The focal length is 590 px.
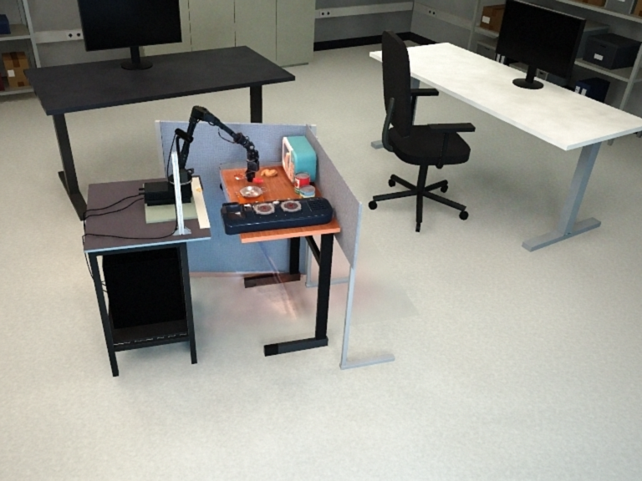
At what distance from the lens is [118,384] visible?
2.527 metres

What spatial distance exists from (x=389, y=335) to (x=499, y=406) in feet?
1.974

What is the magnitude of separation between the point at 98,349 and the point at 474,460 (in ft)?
5.568

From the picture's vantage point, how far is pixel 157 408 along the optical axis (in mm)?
2430

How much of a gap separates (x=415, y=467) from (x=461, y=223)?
189.3 centimetres

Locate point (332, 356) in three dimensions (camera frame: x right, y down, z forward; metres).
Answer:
(0.052, 0.538, 2.729)

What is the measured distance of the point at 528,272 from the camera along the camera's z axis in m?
3.371

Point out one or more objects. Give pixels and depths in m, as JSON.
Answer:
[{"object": "black toy stove", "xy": [279, 214], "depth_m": 2.374}]

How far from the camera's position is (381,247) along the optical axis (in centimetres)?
350.9

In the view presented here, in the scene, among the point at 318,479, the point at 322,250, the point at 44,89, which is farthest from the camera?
the point at 44,89

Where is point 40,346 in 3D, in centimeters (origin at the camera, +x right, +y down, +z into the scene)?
(-127.5, 48.4, 268.8)

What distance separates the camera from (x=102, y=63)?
12.488 feet

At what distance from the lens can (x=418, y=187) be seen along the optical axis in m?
3.836

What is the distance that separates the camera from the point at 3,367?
257.6 centimetres

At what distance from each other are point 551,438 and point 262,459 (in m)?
1.171

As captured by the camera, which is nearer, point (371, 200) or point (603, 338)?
point (603, 338)

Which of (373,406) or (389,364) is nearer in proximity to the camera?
(373,406)

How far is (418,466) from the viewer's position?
2.263 m
